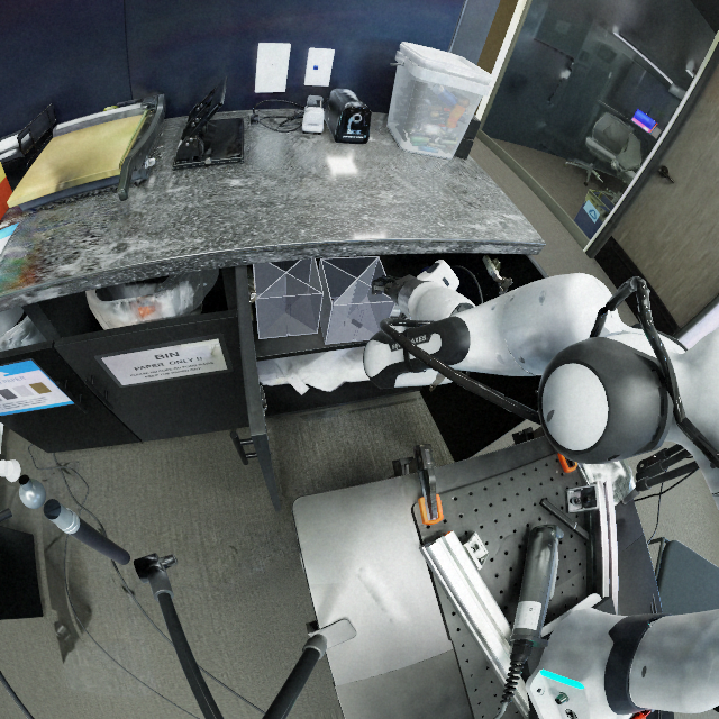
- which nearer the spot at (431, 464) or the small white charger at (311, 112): The spot at (431, 464).
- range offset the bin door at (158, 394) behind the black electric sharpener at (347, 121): 0.114 m.
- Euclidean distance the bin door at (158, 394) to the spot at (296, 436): 0.556 m.
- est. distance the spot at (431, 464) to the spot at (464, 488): 0.075 m.
